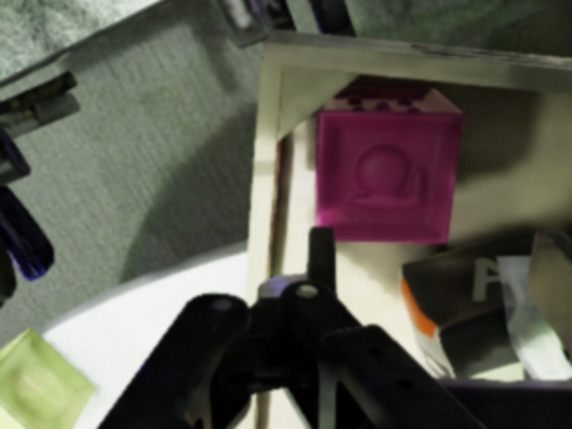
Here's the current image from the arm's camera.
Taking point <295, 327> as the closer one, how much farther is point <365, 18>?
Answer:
I'd say 82.4 cm.
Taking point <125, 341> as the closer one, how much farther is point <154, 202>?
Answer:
I'd say 76.5 cm.
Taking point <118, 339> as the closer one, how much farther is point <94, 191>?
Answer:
I'd say 76.2 cm.
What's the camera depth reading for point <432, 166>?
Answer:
That's 21.5 cm.
